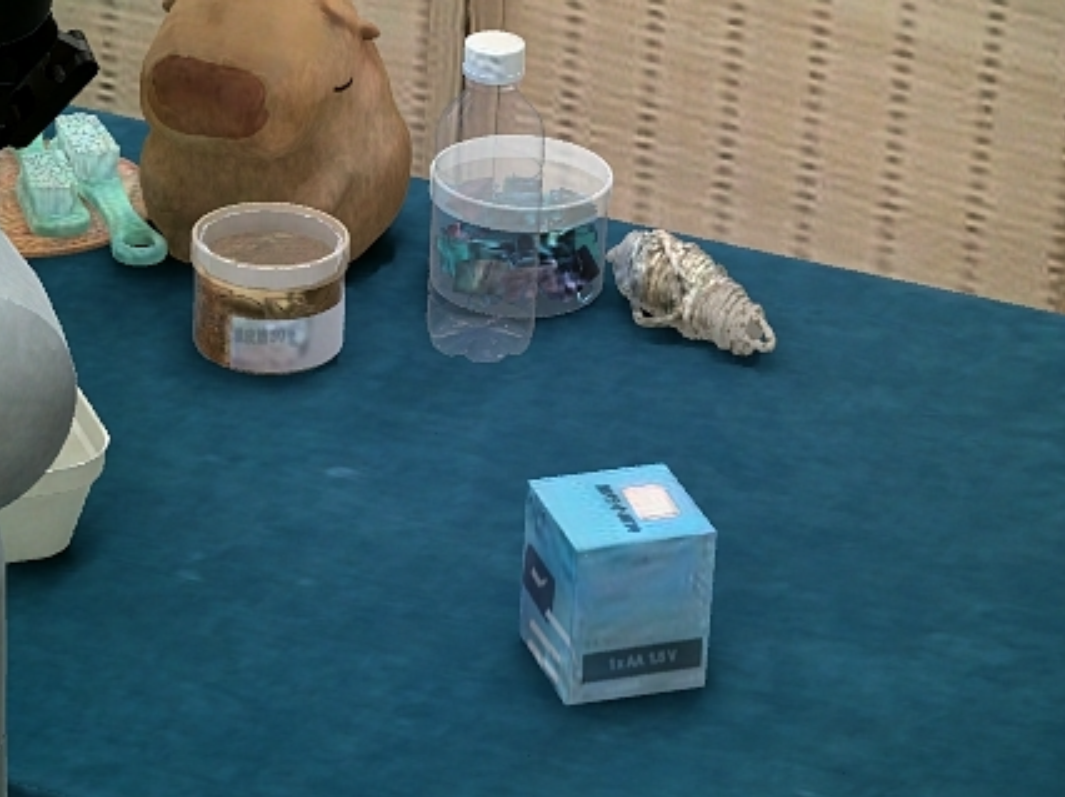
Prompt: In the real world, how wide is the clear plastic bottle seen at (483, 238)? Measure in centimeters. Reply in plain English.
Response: Around 6 cm across.

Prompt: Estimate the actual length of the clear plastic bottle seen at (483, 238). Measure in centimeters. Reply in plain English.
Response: 15 cm.

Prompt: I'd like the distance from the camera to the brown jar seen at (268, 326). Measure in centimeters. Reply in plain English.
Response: Looks like 258 cm.

